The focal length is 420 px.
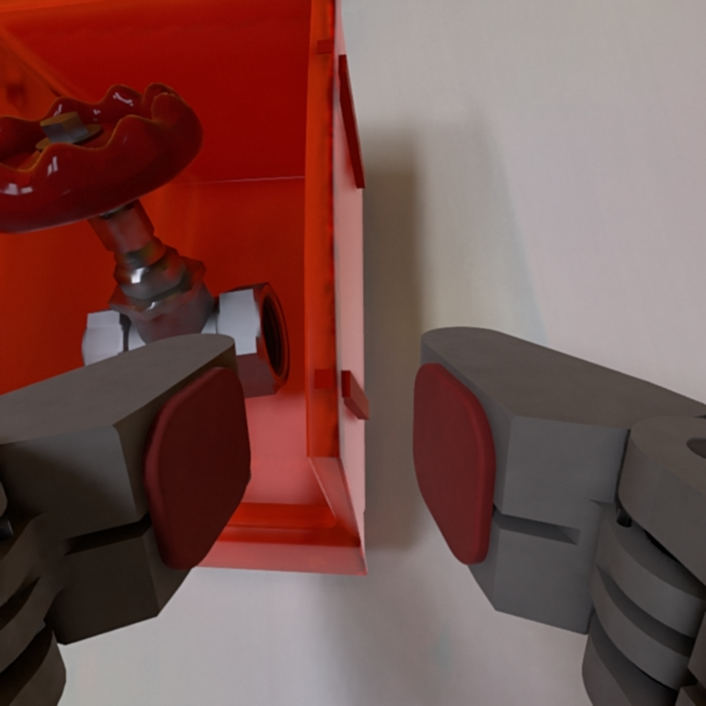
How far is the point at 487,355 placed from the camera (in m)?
0.077

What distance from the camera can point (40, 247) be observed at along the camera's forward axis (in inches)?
5.72

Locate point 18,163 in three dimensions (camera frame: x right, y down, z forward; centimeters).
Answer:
(-8.7, -4.9, 10.8)

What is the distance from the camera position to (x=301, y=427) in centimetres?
16.4

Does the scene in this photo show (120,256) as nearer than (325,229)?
No

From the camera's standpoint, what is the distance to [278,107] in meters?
0.157

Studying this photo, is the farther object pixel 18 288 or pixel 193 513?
pixel 18 288

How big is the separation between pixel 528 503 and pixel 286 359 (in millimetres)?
122

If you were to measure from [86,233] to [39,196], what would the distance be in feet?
0.310

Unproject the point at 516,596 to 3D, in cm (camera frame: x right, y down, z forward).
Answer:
(2.5, 3.7, 6.3)

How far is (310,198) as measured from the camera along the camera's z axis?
0.326 ft

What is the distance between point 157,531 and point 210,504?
0.041 ft

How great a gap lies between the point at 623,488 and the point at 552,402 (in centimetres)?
1.4

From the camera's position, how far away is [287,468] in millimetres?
161

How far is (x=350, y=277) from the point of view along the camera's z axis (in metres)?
0.134

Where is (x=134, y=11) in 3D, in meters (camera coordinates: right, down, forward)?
(-0.066, -0.104, 0.126)

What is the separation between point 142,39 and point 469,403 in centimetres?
15.6

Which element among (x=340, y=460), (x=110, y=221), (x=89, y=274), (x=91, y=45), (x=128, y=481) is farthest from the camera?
(x=89, y=274)

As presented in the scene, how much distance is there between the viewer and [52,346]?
14.9 centimetres

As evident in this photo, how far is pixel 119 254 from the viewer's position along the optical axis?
12.1 cm

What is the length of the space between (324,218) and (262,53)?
3.24 inches

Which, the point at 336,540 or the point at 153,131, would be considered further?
the point at 336,540

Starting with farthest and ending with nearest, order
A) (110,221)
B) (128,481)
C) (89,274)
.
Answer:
(89,274) → (110,221) → (128,481)
